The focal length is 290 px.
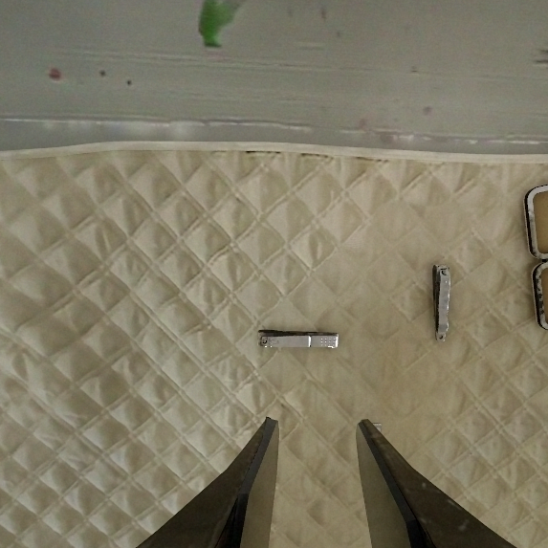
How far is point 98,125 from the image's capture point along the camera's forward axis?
27.6 cm

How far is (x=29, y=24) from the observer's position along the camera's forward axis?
0.273 m

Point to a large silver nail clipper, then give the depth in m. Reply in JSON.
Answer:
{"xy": [293, 339], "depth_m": 0.250}

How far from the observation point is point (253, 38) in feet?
0.813

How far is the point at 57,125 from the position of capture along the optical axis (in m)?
0.281

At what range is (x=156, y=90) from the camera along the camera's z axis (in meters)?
0.265

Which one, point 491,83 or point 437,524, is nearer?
point 437,524

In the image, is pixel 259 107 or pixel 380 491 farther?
pixel 259 107

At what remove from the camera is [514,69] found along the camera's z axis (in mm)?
220

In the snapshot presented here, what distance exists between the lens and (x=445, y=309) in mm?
231

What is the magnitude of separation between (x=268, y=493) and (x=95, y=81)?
0.329 m

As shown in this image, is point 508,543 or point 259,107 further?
point 259,107

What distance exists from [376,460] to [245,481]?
1.43 inches

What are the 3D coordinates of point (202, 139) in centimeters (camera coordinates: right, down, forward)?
(-5.7, -11.8, 26.4)

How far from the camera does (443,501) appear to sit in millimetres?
56

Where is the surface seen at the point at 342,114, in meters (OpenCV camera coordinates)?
(0.064, -0.138, 0.244)

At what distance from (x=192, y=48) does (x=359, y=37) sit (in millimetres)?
140

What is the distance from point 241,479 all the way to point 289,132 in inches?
9.93
